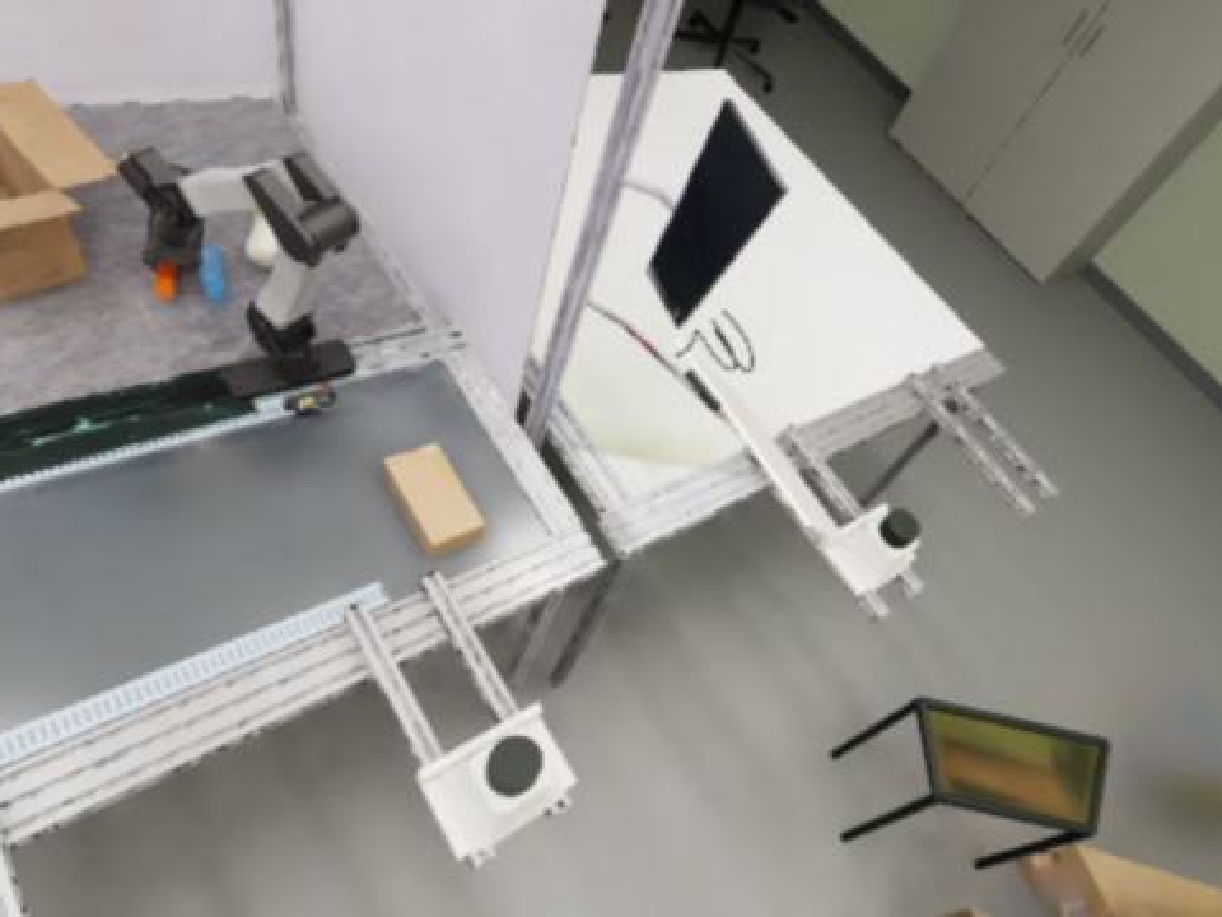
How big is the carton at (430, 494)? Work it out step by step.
Actual span ≈ 18.9 cm
Opposite edges: (406, 451), (460, 546)
Span in pixels = √((460 − 406)² + (546 − 451)²) = 109 px
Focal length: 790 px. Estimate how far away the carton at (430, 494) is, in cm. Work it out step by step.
Depth = focal length × actual span ÷ span in pixels = 790 × 18.9 ÷ 109 = 137.0 cm
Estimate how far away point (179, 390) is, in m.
1.276
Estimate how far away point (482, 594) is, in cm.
127.2
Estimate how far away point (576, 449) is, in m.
1.485
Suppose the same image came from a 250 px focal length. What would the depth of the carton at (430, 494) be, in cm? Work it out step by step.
Depth = focal length × actual span ÷ span in pixels = 250 × 18.9 ÷ 109 = 43.3 cm
